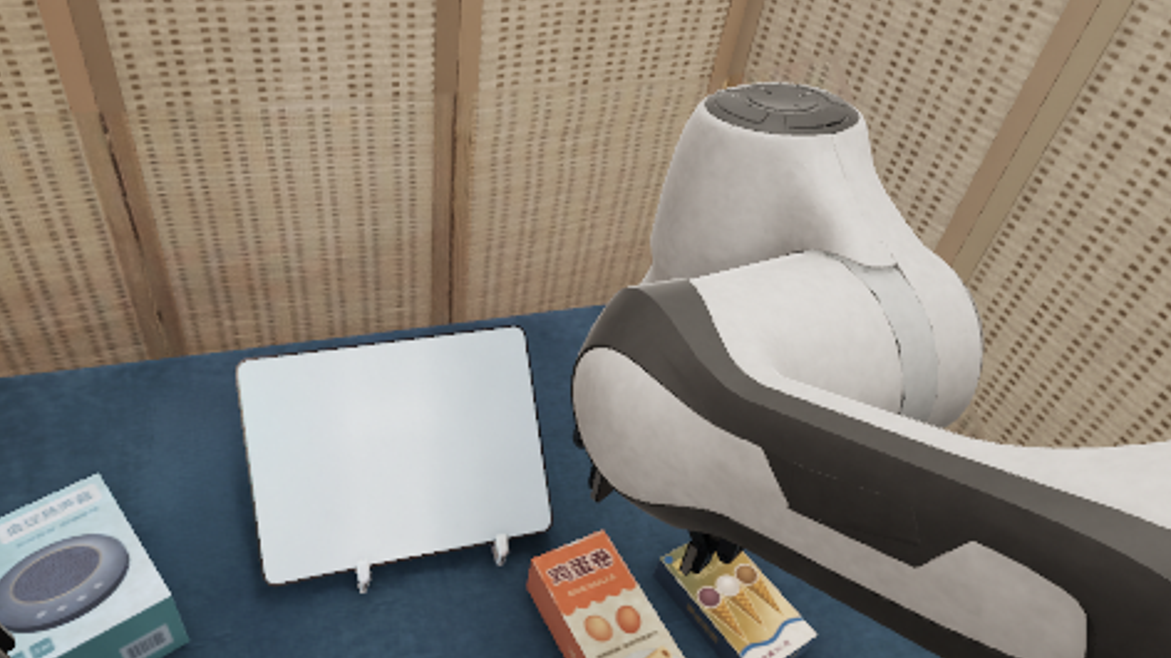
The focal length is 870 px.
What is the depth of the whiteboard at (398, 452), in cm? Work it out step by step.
Physical size ~ 29.8 cm
Endpoints: (248, 474), (540, 432)
Size in the image = sqrt((540 - 248)**2 + (474 - 432)**2) = 295 px
Distance = focal length * physical size / size in the image = 870 * 29.8 / 295 = 87.9 cm
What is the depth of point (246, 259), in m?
1.426
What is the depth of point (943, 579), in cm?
23.6
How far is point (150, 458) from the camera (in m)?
0.965
